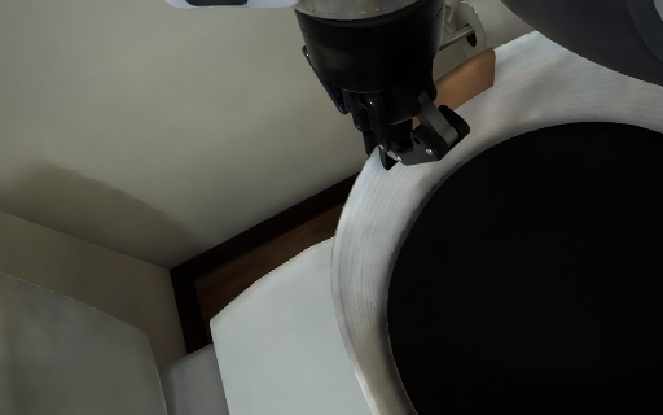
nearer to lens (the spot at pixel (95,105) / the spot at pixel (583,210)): spot at pixel (583,210)
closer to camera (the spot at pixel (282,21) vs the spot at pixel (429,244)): spot at pixel (429,244)
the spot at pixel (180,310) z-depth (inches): 43.3
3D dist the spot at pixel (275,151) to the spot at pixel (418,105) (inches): 27.0
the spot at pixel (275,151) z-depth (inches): 34.7
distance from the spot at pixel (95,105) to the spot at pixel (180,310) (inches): 26.0
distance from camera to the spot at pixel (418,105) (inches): 8.7
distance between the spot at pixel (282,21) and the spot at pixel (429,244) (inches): 17.1
